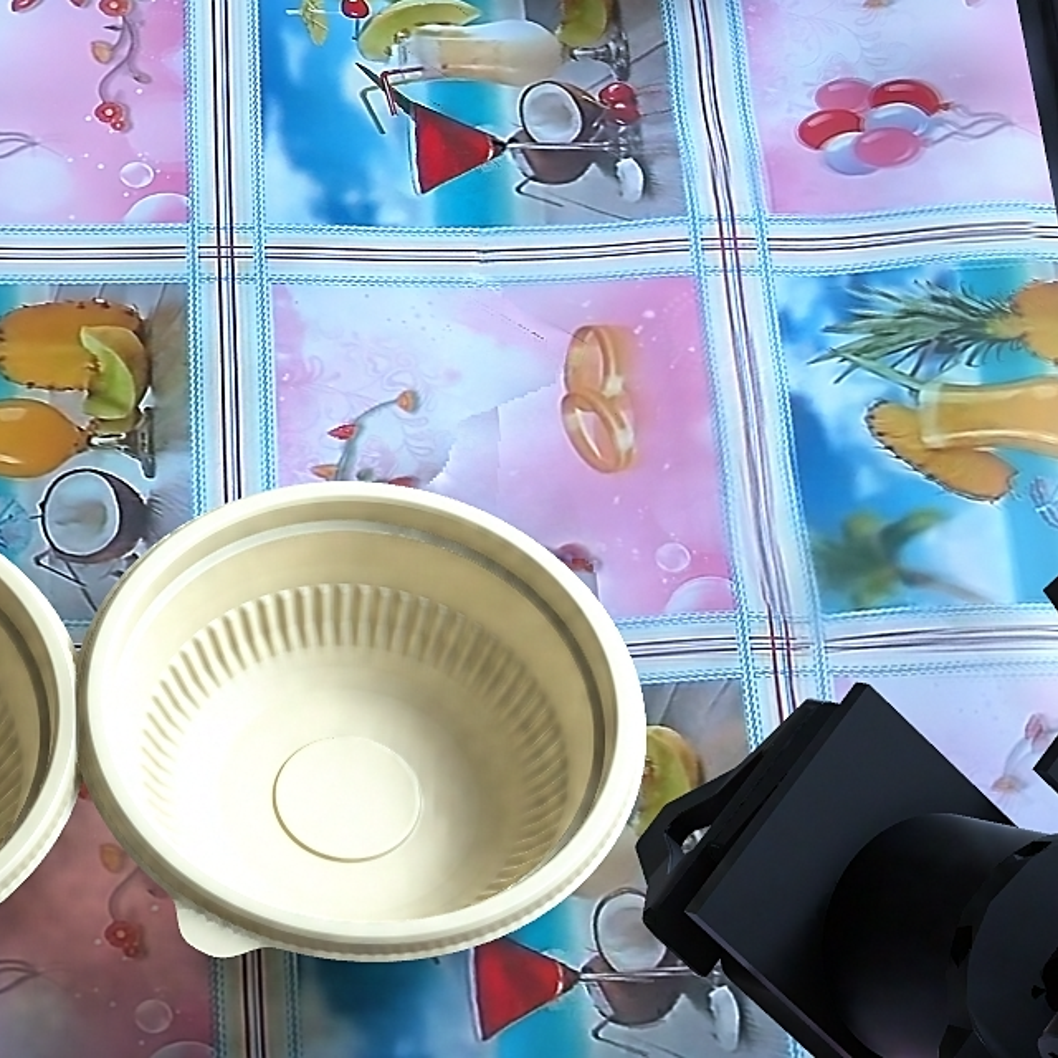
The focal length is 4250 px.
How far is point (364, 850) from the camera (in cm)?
114.9
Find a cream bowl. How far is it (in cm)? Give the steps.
Location: (505, 681)
Opposite edges: (79, 721), (645, 721)
Apparent span = 645 - 79 = 566 px
Real span ~ 15.0 cm
Distance from the camera = focal length * real span / apparent span = 4250 * 15.0 / 566 = 112.6 cm
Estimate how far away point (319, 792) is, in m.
1.16
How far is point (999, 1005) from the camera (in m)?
0.88
